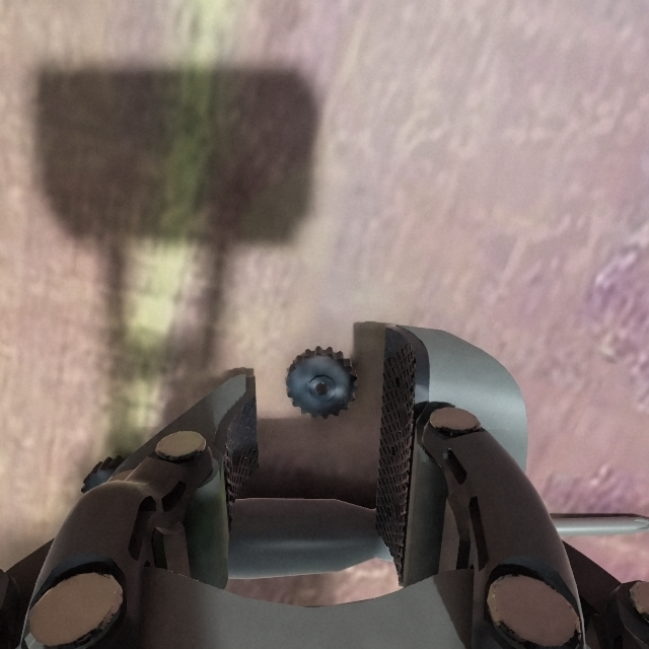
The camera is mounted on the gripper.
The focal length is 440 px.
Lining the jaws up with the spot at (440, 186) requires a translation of 33 mm right and 57 mm up.
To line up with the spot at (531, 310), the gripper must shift right.
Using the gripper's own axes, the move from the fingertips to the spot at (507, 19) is 46 mm right, 96 mm up and 14 mm forward.
